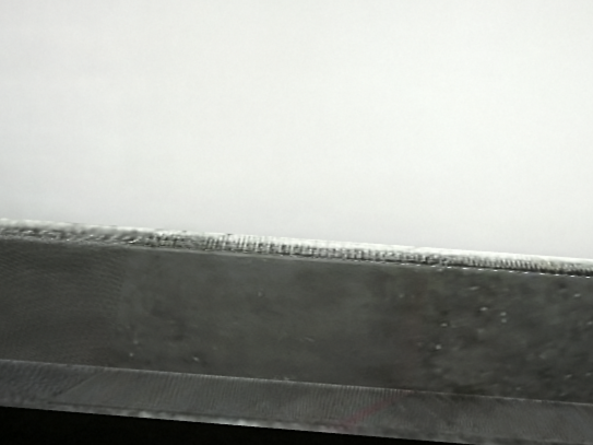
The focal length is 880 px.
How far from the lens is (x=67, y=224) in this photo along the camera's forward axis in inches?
21.20

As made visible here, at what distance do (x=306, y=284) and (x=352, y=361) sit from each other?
0.216 ft

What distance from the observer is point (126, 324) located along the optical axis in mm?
556

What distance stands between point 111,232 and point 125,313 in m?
0.054

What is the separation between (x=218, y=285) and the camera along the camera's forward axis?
0.535 meters

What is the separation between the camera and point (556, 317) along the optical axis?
530mm

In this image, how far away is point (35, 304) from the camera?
55.3cm

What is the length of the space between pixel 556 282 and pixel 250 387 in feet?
0.666

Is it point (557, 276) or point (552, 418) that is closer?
point (557, 276)

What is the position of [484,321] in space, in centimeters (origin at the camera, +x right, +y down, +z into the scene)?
(11.4, 6.1, 53.5)

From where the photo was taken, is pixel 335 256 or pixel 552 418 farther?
pixel 552 418

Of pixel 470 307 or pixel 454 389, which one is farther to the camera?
pixel 454 389

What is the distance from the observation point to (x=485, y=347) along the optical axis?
54.5cm

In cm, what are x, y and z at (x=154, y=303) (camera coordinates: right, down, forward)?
(-8.8, 5.0, 54.6)

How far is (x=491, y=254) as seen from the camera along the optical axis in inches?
20.80

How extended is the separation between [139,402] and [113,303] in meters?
0.065

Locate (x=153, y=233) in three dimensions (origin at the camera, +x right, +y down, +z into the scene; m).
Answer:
(-0.087, 0.007, 0.534)

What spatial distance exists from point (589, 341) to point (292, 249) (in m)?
0.191

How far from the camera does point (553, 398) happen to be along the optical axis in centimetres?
56.4

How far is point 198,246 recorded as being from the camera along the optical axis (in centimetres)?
52.4

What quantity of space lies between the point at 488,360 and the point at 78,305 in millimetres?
260
